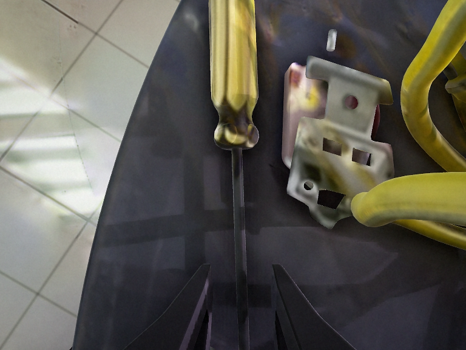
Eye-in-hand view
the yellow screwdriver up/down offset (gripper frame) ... 59 millimeters up
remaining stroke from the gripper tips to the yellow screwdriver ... 32 millimeters
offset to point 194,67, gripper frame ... 21 millimeters to the left, 63 millimeters up, 54 millimeters forward
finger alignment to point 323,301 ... 34 millimeters to the right, 22 millimeters down
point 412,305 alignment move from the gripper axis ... 73 millimeters to the right, 27 millimeters down
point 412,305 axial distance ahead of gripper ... 13 millimeters
